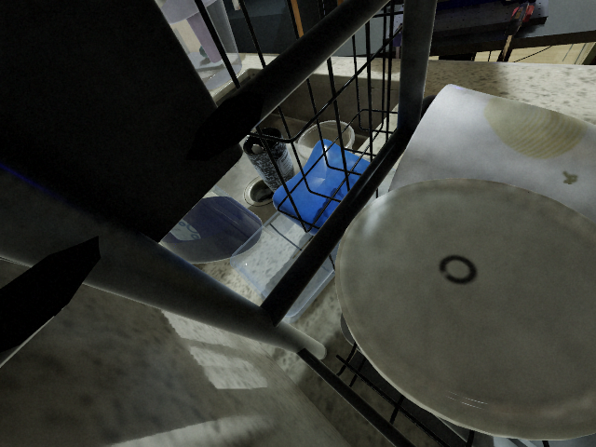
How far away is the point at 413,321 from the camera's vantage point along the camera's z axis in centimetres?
8.2

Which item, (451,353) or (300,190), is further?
(300,190)

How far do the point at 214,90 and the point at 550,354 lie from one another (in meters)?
0.831

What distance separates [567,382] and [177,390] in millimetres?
128

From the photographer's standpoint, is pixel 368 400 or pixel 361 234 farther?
pixel 368 400

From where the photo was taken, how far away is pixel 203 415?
90 millimetres

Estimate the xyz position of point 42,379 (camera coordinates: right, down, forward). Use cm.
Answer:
(-6.6, 4.0, 5.8)

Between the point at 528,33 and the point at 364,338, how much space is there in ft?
2.239

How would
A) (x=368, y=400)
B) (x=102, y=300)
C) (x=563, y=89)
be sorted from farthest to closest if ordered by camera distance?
(x=563, y=89)
(x=368, y=400)
(x=102, y=300)

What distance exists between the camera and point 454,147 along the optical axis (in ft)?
0.426

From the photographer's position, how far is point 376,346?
80mm

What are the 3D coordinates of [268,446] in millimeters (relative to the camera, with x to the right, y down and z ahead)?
(-14, 103, 105)

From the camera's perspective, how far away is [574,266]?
0.075 meters

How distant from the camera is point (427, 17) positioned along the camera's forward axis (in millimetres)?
109

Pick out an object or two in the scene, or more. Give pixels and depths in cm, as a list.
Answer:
- white dish (493, 313): 7.6 cm

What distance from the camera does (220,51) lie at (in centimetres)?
7.7

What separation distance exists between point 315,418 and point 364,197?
17.8cm

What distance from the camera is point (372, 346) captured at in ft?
0.262
